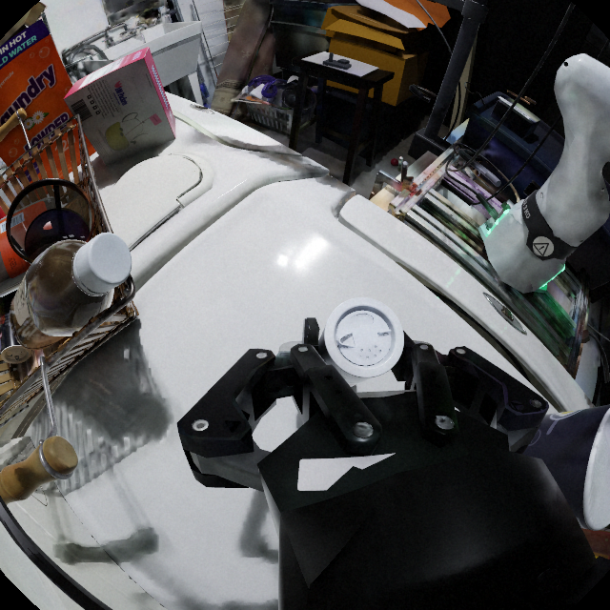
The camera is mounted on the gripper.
From this vantage point, how far off is the pink grey box located at (116,121) (inches)? A rough figure will do.
about 10 inches

Compute the depth difference, point (99,181) minus point (323,462). (in inches) A rough figure will do.
about 9 inches

If I drew a straight line from the pink grey box located at (116,121) to the brownish bottle located at (43,296), how long would it be (inches)? A rough figure will do.
about 12 inches

Length of the straight line joining point (99,181) and the white molded panel located at (124,211) (inches)? A rough figure will do.
about 5 inches

What is the direct line distance between point (572,183) and point (482,552) (inches)? A rough figure will do.
about 17 inches

I'm wondering how far point (1,330) is from point (323,462). (in inches) A rough figure will do.
about 13 inches

Can you tell if point (1,330) is more than 4.1 inches away from the camera?
yes

